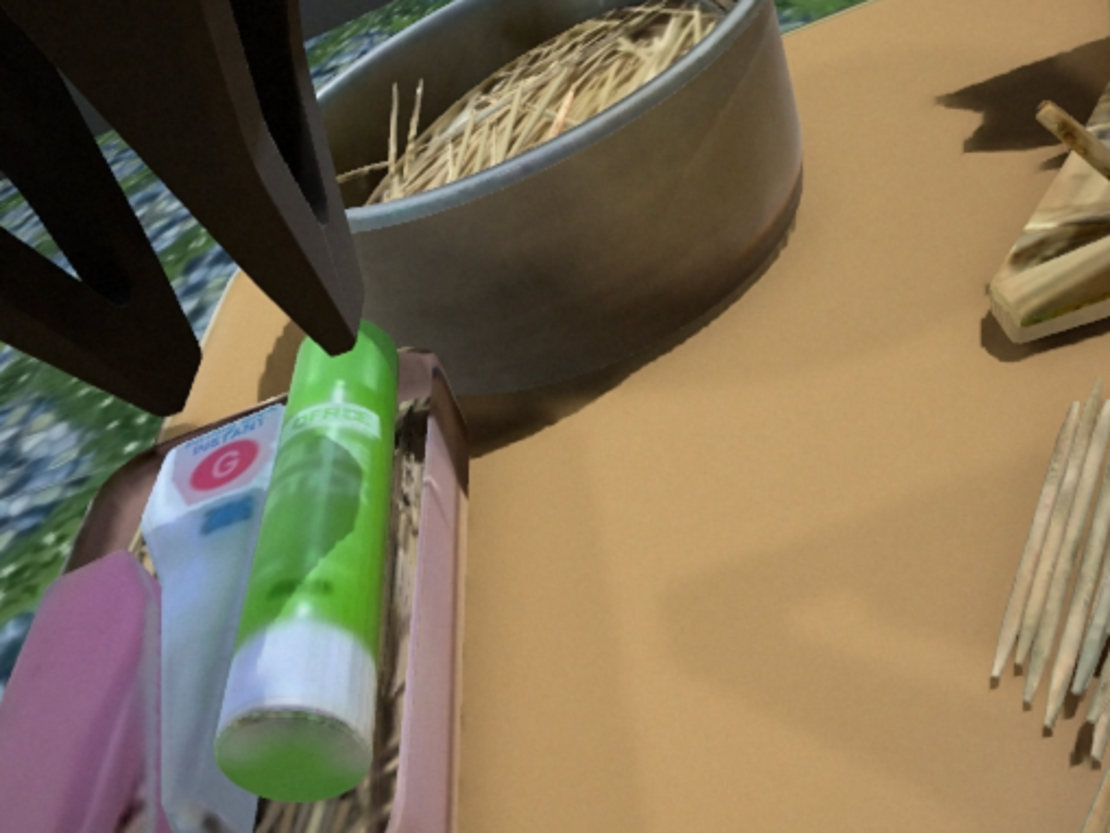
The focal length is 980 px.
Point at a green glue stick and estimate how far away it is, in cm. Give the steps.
Position in the image: (321, 476)
Edges: (277, 447), (392, 460)
Size in pixels = √((392 − 277)² + (460 − 447)²) = 116 px
Actual size ≈ 1.8 cm
Distance = focal length × actual size ÷ size in pixels = 980 × 1.8 ÷ 116 = 15.2 cm
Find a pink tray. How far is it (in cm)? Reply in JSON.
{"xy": [448, 448], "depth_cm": 17.1}
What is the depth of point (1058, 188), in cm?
16.2
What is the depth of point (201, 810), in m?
0.122
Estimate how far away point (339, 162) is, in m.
0.246
